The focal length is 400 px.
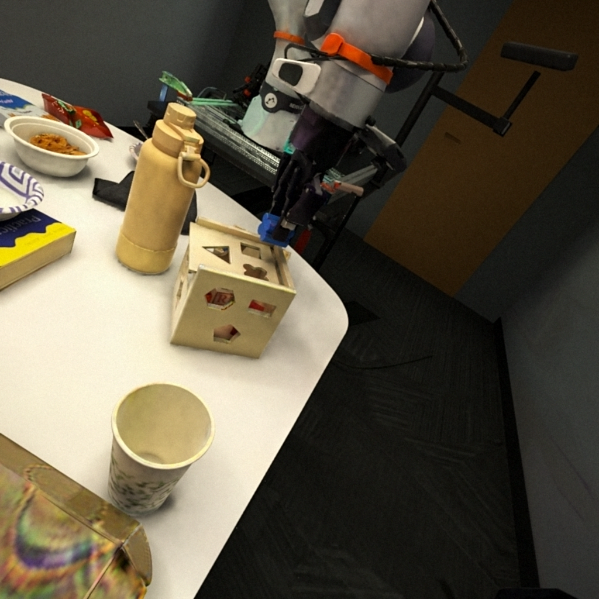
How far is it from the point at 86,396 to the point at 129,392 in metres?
0.14

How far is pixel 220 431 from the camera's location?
506 mm

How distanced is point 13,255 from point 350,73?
473mm

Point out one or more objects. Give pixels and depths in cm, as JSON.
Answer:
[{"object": "wooden shape sorter cube", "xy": [229, 269], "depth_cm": 55.5}, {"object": "patterned paper cup", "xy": [165, 447], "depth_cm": 42.3}, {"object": "beige water bottle", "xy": [152, 239], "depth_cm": 63.4}]

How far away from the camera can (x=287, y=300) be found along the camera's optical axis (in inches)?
22.44

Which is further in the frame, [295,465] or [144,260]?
[295,465]

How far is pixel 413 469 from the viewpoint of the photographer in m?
1.65

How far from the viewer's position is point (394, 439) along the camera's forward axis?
5.712 ft

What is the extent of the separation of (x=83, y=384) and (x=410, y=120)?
1298mm

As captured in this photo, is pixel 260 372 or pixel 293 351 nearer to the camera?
pixel 260 372

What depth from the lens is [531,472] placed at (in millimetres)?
1786

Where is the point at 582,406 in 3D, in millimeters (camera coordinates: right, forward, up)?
(1236, 1746, -468)

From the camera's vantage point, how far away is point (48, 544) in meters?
0.28

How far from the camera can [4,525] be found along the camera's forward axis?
281 mm

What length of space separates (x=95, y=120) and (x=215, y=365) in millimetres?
801

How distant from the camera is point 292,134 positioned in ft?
1.70

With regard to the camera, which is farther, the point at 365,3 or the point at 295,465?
the point at 295,465

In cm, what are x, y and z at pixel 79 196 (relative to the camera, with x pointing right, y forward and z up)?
(-41.9, 76.1, 19.5)
